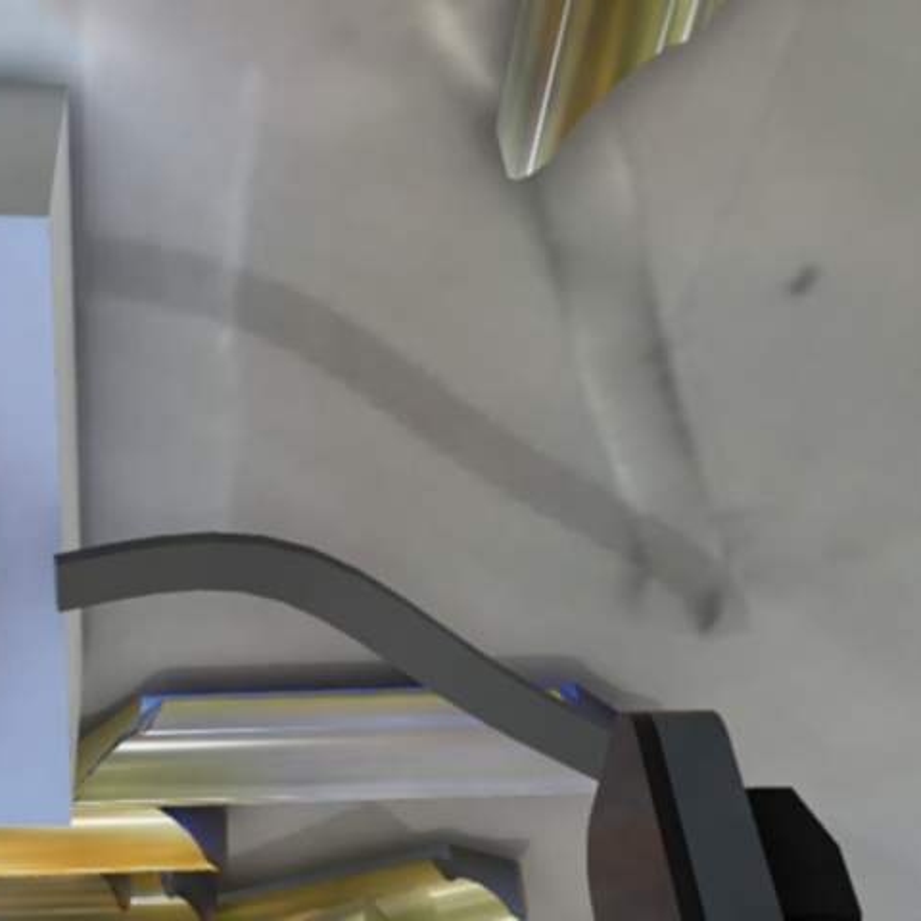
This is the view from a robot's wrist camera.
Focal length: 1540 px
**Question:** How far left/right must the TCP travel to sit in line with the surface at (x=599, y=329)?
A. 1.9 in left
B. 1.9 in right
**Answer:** B. 1.9 in right

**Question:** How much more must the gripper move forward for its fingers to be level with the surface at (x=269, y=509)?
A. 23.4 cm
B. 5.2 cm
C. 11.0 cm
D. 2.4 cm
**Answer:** C. 11.0 cm

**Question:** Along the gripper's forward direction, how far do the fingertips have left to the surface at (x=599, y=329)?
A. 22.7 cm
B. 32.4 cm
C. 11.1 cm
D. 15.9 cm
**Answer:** C. 11.1 cm

